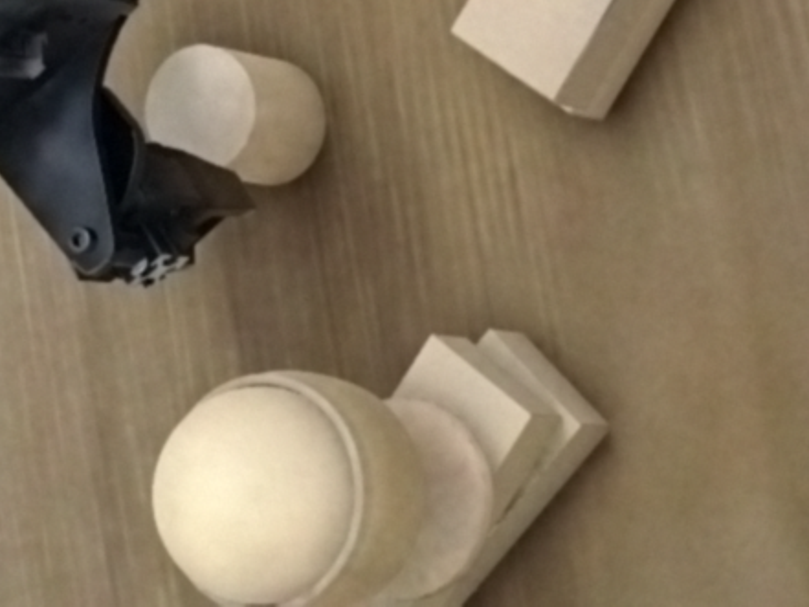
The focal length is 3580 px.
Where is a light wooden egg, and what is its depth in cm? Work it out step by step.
Location: (287, 485)
Edges: (152, 495), (353, 495)
Span in pixels = 353 − 152 = 201 px
Real span ≈ 3.9 cm
Distance = focal length × real span / span in pixels = 3580 × 3.9 / 201 = 69.5 cm
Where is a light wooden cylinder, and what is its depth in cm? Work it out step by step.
Location: (252, 110)
Edges: (146, 91), (324, 136)
Span in pixels = √((324 − 146)² + (136 − 91)²) = 184 px
Real span ≈ 4.2 cm
Distance = focal length × real span / span in pixels = 3580 × 4.2 / 184 = 81.7 cm
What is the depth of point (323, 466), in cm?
68.1
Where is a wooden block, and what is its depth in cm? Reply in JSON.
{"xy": [472, 393], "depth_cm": 74.0}
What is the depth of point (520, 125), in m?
0.78
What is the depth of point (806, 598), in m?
0.73
